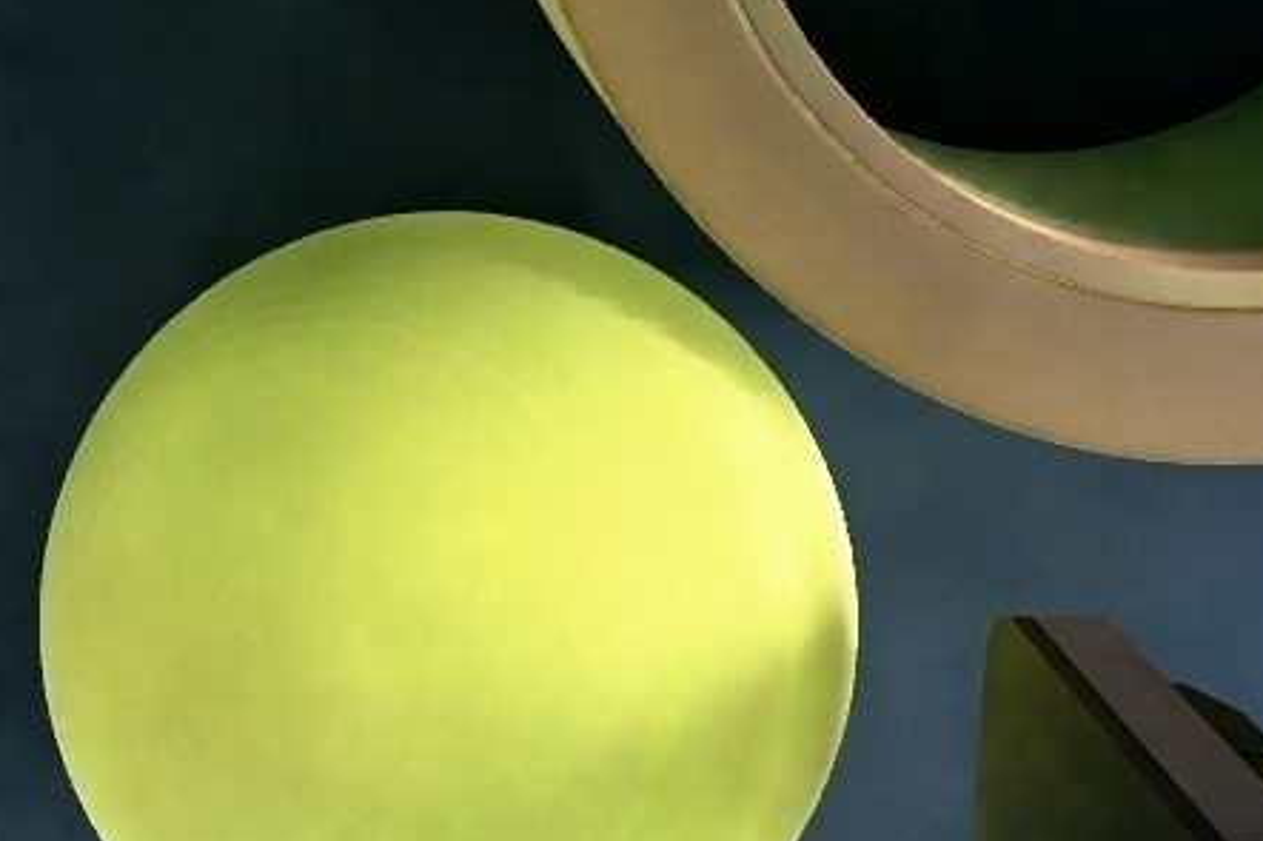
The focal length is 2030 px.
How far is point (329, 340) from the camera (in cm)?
14.2
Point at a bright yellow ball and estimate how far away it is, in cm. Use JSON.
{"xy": [477, 437], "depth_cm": 13.6}
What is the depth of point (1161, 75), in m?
0.18
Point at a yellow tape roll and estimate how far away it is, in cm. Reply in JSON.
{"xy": [1096, 297], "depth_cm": 14.0}
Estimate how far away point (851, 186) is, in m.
0.14
